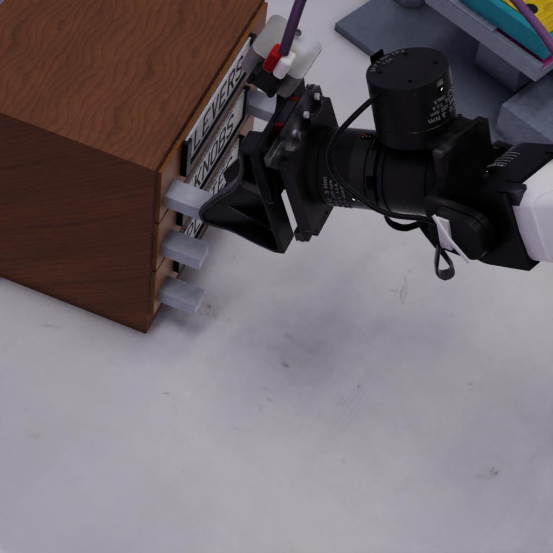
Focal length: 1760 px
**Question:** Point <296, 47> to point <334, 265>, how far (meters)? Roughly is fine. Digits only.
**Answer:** 0.3

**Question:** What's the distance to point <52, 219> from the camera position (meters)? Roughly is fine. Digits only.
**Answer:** 1.4

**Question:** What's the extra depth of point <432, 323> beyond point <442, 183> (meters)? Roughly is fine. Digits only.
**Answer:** 0.3

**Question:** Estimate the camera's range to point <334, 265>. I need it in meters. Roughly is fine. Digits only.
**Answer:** 1.5

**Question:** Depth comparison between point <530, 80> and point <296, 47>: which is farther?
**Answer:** point <530, 80>

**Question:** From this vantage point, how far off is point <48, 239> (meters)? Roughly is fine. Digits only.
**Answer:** 1.4

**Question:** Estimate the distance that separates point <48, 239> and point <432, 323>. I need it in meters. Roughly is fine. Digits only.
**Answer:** 0.3

